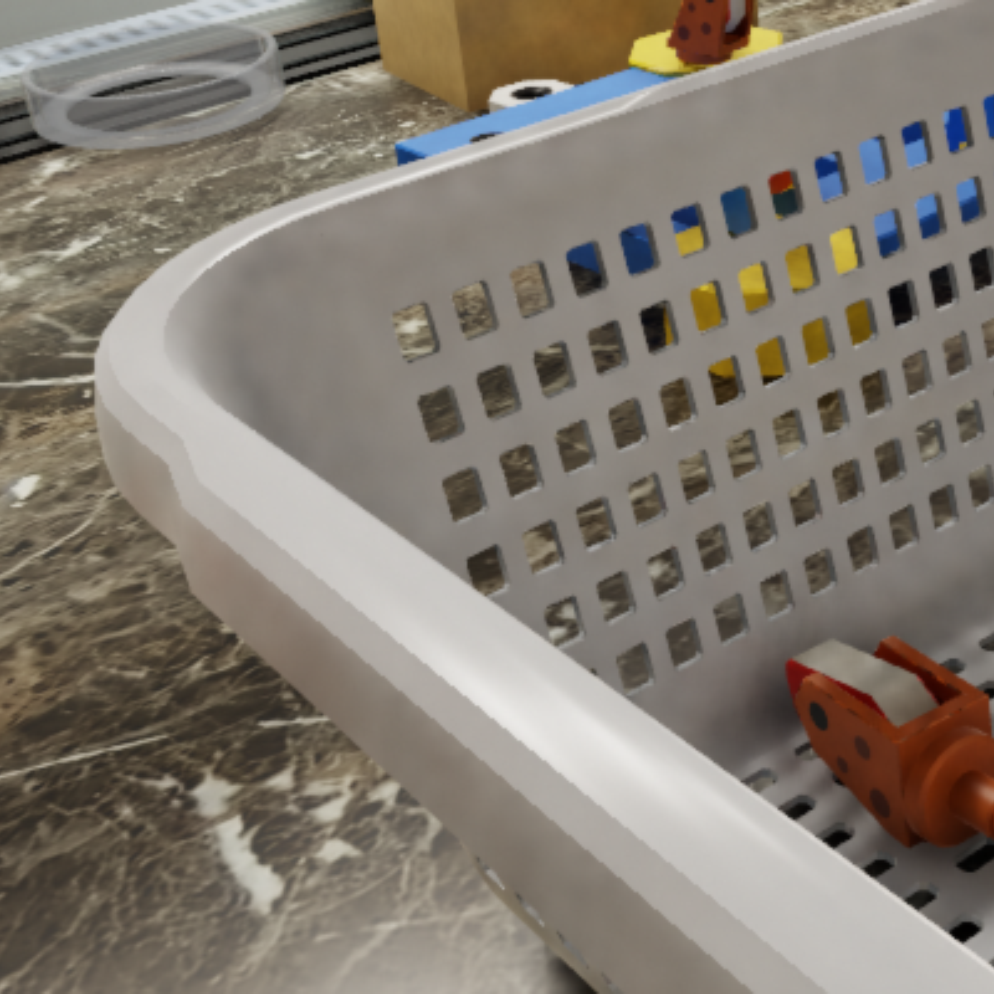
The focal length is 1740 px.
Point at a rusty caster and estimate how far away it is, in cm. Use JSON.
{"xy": [943, 721], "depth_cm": 26.8}
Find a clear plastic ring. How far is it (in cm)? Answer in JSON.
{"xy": [150, 45], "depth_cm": 71.0}
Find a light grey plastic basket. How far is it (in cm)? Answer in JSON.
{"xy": [314, 458], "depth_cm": 24.5}
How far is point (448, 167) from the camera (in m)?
0.260
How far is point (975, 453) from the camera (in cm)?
32.7
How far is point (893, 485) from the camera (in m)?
0.316
